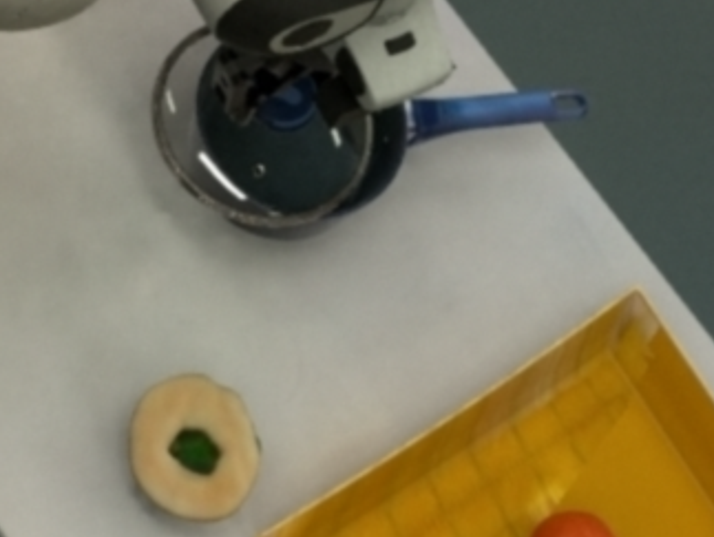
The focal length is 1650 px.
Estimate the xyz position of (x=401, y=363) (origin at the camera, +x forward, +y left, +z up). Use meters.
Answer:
(1.354, -0.036, -0.078)

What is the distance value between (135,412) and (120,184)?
0.211m

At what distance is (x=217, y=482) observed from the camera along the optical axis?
47.54 inches

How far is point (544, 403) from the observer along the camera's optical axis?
54.21 inches

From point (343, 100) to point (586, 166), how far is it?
4.443 feet

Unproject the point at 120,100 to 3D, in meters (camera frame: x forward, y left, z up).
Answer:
(1.356, 0.194, 0.138)

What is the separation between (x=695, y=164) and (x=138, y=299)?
1300 millimetres

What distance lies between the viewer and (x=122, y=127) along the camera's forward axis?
1.350 meters

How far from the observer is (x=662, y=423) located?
139.9 centimetres

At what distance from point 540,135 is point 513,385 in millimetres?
252

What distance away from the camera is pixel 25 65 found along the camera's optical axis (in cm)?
134.2

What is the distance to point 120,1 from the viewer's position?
4.544 feet

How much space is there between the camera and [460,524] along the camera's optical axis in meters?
1.321

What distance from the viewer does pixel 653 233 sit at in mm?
2350
